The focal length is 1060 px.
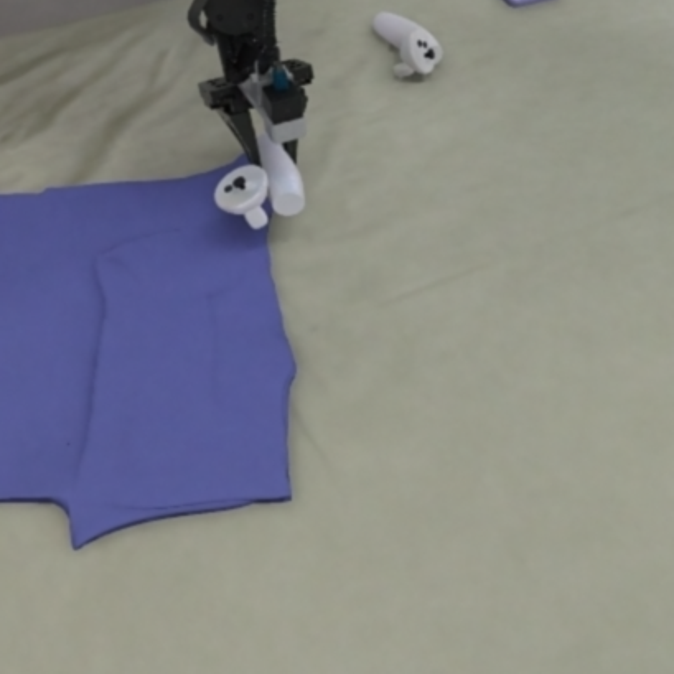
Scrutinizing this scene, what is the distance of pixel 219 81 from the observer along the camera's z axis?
100.5cm

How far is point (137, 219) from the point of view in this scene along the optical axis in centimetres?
107.3

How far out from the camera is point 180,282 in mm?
1013

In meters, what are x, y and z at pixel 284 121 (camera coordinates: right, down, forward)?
(-0.047, -0.189, 0.922)

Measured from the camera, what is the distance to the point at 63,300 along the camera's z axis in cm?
101.1

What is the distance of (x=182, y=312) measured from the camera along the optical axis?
0.991 meters

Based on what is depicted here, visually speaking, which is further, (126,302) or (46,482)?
(126,302)

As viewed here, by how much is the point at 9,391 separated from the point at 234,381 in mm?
200

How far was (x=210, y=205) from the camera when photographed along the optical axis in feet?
3.549

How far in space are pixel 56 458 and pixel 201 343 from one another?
163 mm

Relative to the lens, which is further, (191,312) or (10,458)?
(191,312)

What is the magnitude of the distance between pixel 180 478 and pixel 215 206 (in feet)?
1.047

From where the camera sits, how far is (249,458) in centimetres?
89.2

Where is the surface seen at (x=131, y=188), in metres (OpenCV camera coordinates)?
(-0.218, -0.156, 1.109)

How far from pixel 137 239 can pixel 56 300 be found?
0.100 metres

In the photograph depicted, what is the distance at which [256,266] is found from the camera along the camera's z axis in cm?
103.2
